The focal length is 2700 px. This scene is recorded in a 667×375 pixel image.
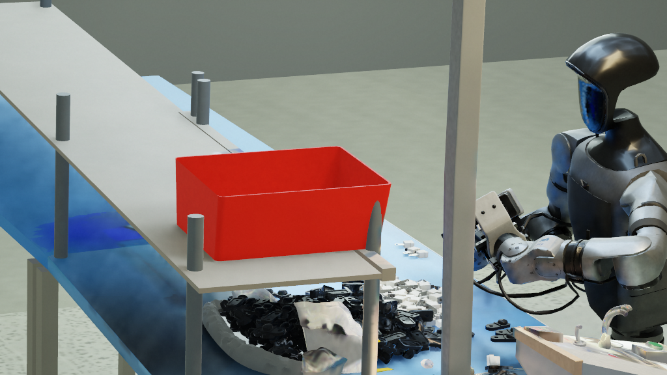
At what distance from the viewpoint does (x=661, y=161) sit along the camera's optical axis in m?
4.241

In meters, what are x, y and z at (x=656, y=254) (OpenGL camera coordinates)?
(0.479, -0.099, -3.996)

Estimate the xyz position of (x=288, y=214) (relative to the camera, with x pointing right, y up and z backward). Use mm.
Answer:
(-66, -40, -3975)

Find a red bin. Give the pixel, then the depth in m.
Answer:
[271,185], 4.185 m

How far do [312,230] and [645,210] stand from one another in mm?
512

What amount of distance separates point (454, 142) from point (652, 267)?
34.7 centimetres

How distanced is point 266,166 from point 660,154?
0.624 meters

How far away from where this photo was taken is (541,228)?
453.0cm

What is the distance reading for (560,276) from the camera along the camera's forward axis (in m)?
4.063

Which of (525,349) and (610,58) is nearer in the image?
(525,349)

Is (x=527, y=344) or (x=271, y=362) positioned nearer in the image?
(x=527, y=344)

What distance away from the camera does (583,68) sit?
164.98 inches

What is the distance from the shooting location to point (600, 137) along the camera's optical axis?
4.343 meters

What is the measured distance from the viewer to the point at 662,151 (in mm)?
4264

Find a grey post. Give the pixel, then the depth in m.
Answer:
(462, 195), 4.020 m

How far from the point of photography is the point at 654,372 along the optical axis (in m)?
3.809

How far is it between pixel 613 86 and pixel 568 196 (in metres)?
0.250

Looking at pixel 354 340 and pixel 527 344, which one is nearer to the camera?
pixel 527 344

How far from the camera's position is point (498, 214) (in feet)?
13.666
